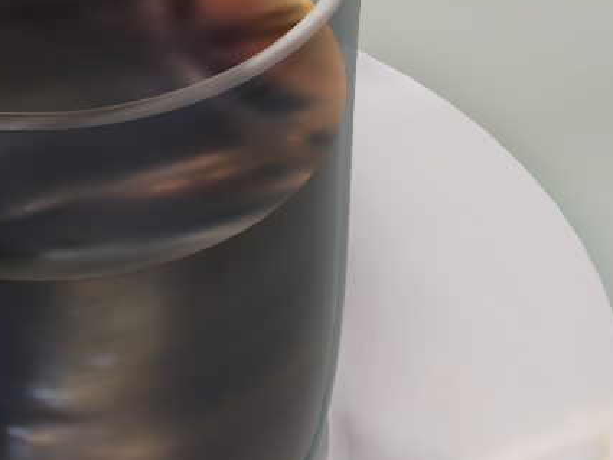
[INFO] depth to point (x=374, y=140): 19.3 inches
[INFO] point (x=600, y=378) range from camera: 17.6 inches
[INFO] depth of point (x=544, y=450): 17.2 inches
